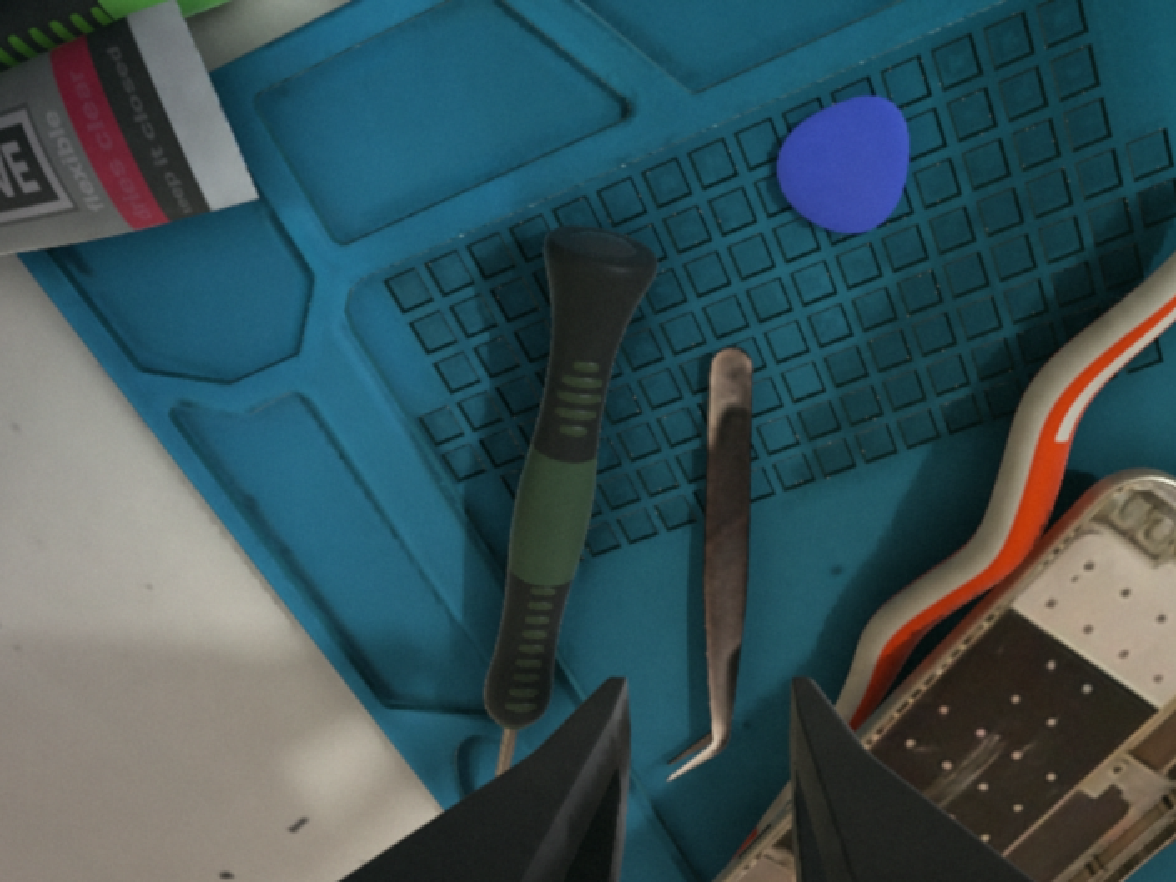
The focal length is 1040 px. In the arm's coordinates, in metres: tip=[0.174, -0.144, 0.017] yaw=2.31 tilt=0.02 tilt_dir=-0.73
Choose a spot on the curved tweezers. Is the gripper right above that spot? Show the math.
Curved tweezers: pixel (721, 481)
Going straight down, the gripper lands at: (719, 578)
Offset right in the image ~ 0.001 m
Offset up in the image ~ 0.021 m
Image right, in the arm's axes = (cos(yaw), sin(yaw)) = (cos(2.31), sin(2.31)) = (-0.674, 0.739)
Image up, in the arm's axes = (-sin(yaw), cos(yaw)) = (-0.739, -0.674)
Move = offset right * image right + offset up * image up = 0.001 * (-0.674, 0.739) + 0.021 * (-0.739, -0.674) = (-0.016, -0.013) m
New position = tip + move = (0.174, -0.144) + (-0.016, -0.013) = (0.158, -0.157) m
Distance to move = sqrt((-0.016)**2 + (-0.013)**2) = 0.021 m
Lined up (within 0.02 m)? 0.021 >= 0.02, so no
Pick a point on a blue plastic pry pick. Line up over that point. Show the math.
Blue plastic pry pick: pixel (866, 157)
Going straight down, the gripper lands at: (719, 578)
Offset right in the image ~ 0.024 m
Offset up in the image ~ 0.077 m
Image right, in the arm's axes = (cos(yaw), sin(yaw)) = (cos(2.31), sin(2.31)) = (-0.674, 0.739)
Image up, in the arm's axes = (-sin(yaw), cos(yaw)) = (-0.739, -0.674)
Move = offset right * image right + offset up * image up = 0.024 * (-0.674, 0.739) + 0.077 * (-0.739, -0.674) = (-0.073, -0.034) m
New position = tip + move = (0.174, -0.144) + (-0.073, -0.034) = (0.101, -0.178) m
Distance to move = sqrt((-0.073)**2 + (-0.034)**2) = 0.081 m
Lined up already (within 0.02 m)? 0.081 >= 0.02, so no
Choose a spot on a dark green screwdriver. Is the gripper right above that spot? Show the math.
Dark green screwdriver: pixel (582, 264)
Going straight down, the gripper lands at: (719, 578)
Offset right in the image ~ -0.019 m
Offset up in the image ~ 0.065 m
Image right, in the arm's axes = (cos(yaw), sin(yaw)) = (cos(2.31), sin(2.31)) = (-0.674, 0.739)
Image up, in the arm's axes = (-sin(yaw), cos(yaw)) = (-0.739, -0.674)
Move = offset right * image right + offset up * image up = -0.019 * (-0.674, 0.739) + 0.065 * (-0.739, -0.674) = (-0.035, -0.058) m
New position = tip + move = (0.174, -0.144) + (-0.035, -0.058) = (0.139, -0.202) m
Distance to move = sqrt((-0.035)**2 + (-0.058)**2) = 0.068 m
Lined up (within 0.02 m)? 0.068 >= 0.02, so no
